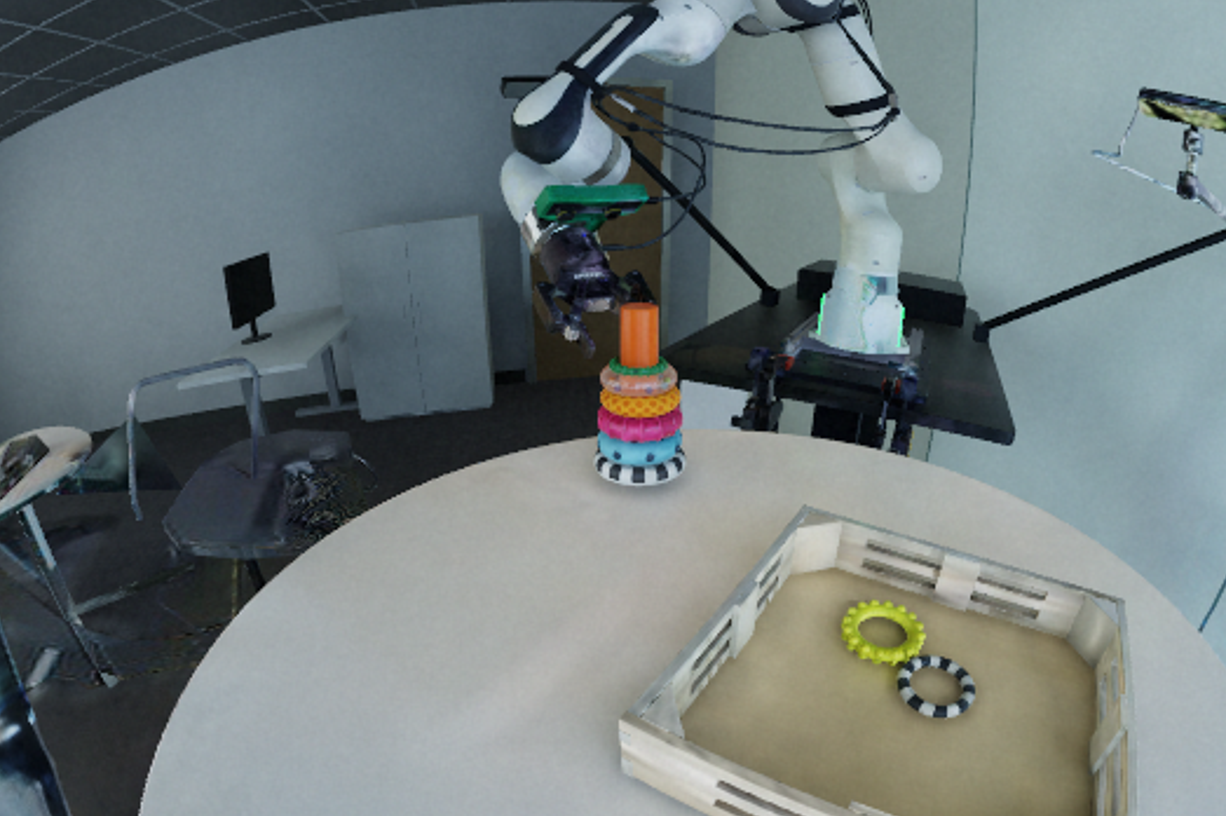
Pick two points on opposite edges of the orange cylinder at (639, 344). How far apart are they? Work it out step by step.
Physical size ≈ 6.8 cm
Edges: (639, 303), (639, 368)
Apparent size = 368 - 303 = 65 px
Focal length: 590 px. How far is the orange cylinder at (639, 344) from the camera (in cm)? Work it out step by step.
Depth = focal length × physical size / apparent size = 590 × 6.8 / 65 = 61.7 cm
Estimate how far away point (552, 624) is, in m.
0.453
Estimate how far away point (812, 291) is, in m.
1.591
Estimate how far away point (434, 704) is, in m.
0.369
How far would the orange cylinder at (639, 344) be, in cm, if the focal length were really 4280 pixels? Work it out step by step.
Depth = focal length × physical size / apparent size = 4280 × 6.8 / 65 = 447.8 cm
